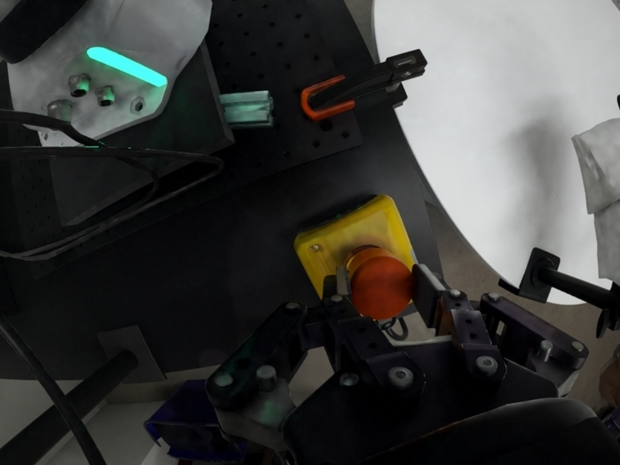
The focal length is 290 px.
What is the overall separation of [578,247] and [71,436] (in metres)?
2.20

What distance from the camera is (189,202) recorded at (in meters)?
0.24

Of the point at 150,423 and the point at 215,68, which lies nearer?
the point at 215,68

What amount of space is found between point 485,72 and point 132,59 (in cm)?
47.2

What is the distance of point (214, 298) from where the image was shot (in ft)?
0.87

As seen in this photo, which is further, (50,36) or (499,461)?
(50,36)

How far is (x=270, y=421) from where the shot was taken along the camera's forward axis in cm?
6.6

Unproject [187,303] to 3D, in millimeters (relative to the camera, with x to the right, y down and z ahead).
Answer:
(-123, 71, 266)

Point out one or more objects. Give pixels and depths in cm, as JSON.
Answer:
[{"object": "black stand", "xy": [532, 289], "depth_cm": 38.0}]

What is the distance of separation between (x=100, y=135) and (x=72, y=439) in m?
1.79

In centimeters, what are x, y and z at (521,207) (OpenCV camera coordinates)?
(33.5, -4.0, 37.3)

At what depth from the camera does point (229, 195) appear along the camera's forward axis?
25.1 cm

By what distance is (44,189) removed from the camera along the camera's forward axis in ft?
0.82

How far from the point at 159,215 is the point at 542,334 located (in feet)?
0.94

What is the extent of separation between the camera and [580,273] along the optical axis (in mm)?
376

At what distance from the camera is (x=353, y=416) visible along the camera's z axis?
0.205ft

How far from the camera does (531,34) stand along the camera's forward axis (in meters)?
0.33

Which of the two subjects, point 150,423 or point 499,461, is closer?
point 499,461
